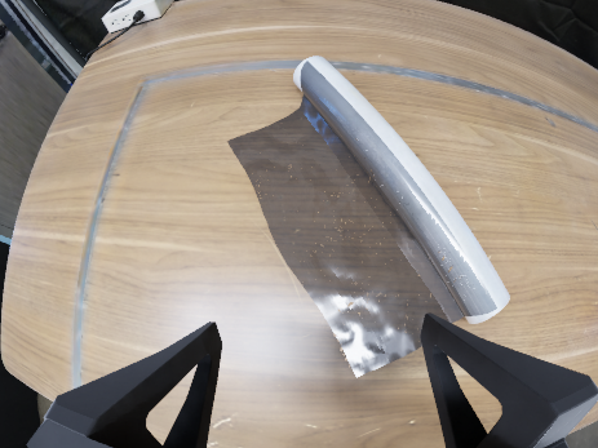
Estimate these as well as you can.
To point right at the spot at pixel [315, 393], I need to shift 0.1 centimeters to the left and 13.0 centimeters down.
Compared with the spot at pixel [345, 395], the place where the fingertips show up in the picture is higher.
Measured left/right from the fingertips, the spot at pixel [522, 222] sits 23.3 centimeters to the right.
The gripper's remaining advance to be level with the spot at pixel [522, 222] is 15.6 centimeters.
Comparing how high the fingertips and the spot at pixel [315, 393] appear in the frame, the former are higher.
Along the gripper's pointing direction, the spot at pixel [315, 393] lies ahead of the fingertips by 6.0 centimeters.
